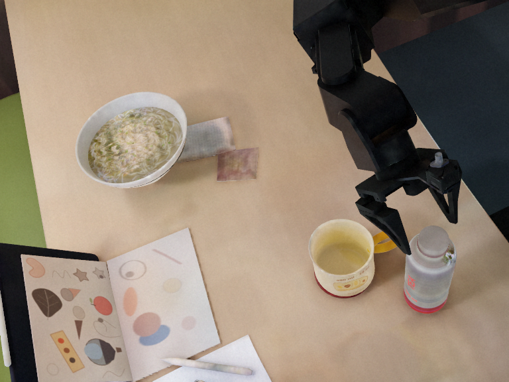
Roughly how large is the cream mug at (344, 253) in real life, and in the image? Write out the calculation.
Real span ≈ 11.4 cm
Opposite edges: (313, 231), (373, 274)
Span in the image = √((373 − 313)² + (274 − 231)²) = 74 px
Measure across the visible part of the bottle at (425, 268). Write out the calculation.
Real span ≈ 6.3 cm
Opposite edges: (405, 263), (453, 275)
Span in the image = √((453 − 405)² + (275 − 263)²) = 49 px
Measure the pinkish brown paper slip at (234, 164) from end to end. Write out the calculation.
Real span ≈ 7.5 cm
Opposite edges: (217, 165), (257, 163)
Span in the image = √((257 − 217)² + (165 − 163)²) = 40 px
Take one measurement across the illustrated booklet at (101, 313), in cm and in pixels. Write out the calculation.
Real span ≈ 27.0 cm
Opposite edges: (30, 325), (208, 297)
Span in the image = √((208 − 30)² + (325 − 297)²) = 180 px
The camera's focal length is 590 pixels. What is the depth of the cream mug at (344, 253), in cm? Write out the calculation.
Distance = focal length × real span ÷ span in the image = 590 × 11.4 ÷ 74 = 90.9 cm
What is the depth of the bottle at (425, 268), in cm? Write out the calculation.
Distance = focal length × real span ÷ span in the image = 590 × 6.3 ÷ 49 = 75.9 cm
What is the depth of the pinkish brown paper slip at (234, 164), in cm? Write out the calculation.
Distance = focal length × real span ÷ span in the image = 590 × 7.5 ÷ 40 = 110.6 cm
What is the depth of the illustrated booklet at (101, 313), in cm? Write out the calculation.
Distance = focal length × real span ÷ span in the image = 590 × 27.0 ÷ 180 = 88.5 cm
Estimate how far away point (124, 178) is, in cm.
101.9
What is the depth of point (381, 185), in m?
0.702
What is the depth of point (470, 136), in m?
1.915
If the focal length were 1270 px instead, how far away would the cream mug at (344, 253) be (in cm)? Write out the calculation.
Distance = focal length × real span ÷ span in the image = 1270 × 11.4 ÷ 74 = 195.6 cm
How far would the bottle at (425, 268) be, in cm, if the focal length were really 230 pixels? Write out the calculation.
Distance = focal length × real span ÷ span in the image = 230 × 6.3 ÷ 49 = 29.6 cm
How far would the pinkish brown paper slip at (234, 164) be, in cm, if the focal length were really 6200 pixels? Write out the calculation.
Distance = focal length × real span ÷ span in the image = 6200 × 7.5 ÷ 40 = 1162.5 cm
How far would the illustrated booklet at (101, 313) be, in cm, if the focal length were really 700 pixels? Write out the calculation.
Distance = focal length × real span ÷ span in the image = 700 × 27.0 ÷ 180 = 105.0 cm
